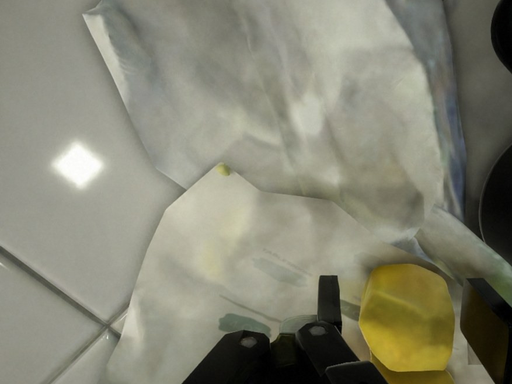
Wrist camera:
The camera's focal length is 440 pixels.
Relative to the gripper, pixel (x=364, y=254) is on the left.
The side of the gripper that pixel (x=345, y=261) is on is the left.
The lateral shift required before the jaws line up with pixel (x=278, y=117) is 4.5 cm to the left.
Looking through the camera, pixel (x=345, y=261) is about 17.1 cm away.
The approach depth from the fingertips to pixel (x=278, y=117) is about 0.8 cm.
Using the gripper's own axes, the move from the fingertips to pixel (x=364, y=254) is 1.2 cm to the left, 1.6 cm up and 0.5 cm forward.
